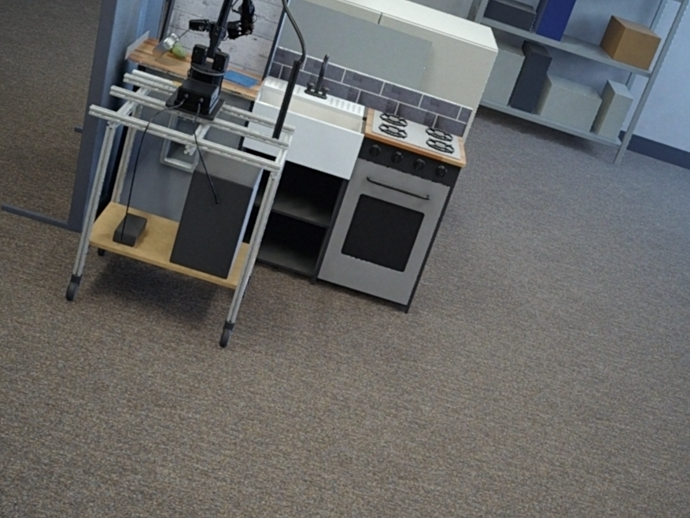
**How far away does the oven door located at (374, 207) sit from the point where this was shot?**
From the viewpoint of this photo, the oven door located at (374, 207) is 3.30m away.

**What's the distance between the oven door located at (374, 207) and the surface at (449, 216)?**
The real-world distance between the oven door located at (374, 207) and the surface at (449, 216) is approximately 1.14m.

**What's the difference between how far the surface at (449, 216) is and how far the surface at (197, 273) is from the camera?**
The extra depth of the surface at (449, 216) over the surface at (197, 273) is 1.55m.

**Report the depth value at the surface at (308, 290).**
Measured from the camera, the surface at (308, 290) is 3.37m away.

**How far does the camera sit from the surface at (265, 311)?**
The surface at (265, 311) has a depth from the camera of 3.15m.

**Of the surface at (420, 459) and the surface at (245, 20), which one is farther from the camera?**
Depth comparison of the surface at (245, 20) and the surface at (420, 459): the farther is the surface at (245, 20).

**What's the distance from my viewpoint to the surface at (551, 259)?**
The z-distance from the camera to the surface at (551, 259) is 4.30m.

